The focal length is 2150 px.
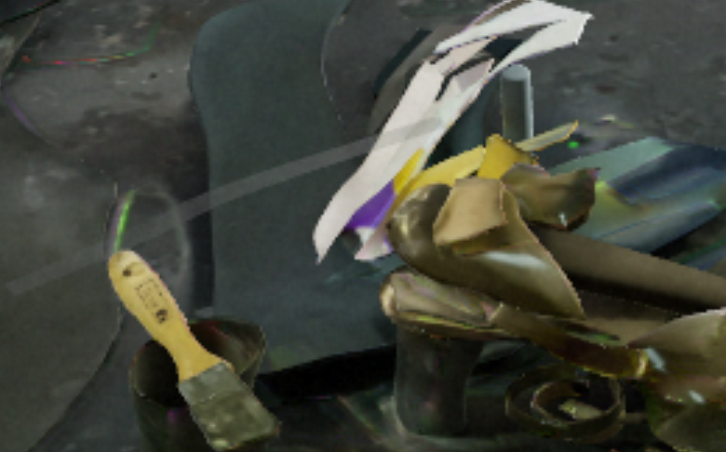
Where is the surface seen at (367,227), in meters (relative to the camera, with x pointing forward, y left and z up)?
(1.094, -0.002, -0.001)

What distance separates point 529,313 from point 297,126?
0.24 m

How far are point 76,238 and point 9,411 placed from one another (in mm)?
133

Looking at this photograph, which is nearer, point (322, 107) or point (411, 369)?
point (411, 369)

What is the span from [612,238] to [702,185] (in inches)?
2.44

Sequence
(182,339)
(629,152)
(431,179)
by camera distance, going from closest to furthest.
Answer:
1. (182,339)
2. (431,179)
3. (629,152)

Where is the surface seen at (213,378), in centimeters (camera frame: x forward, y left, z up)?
(90.6, 6.2, -6.4)

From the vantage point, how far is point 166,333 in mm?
942

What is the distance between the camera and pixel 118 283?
0.98 meters

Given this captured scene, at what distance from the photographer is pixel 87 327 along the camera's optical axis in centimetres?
107.3

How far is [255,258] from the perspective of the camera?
110.3 cm

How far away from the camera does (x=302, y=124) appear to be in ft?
3.83

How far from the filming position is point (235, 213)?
1.13 meters

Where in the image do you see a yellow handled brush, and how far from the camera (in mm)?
(227, 403), 893 mm

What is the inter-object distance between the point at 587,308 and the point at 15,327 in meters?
0.29

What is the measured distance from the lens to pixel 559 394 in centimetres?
96.4

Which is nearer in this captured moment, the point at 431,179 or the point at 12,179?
the point at 431,179

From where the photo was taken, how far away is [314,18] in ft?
3.96
